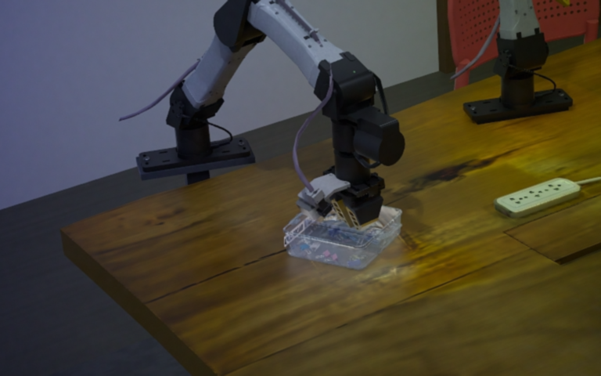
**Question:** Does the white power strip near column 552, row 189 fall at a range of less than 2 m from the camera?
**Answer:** No

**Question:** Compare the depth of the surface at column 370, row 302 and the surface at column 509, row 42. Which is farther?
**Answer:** That's the surface at column 509, row 42.

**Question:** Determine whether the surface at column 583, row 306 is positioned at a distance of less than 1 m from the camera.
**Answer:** No

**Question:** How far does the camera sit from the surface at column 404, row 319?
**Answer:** Close to 2.33 m.

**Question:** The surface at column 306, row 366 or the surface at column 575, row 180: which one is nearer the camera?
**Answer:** The surface at column 306, row 366, I think.

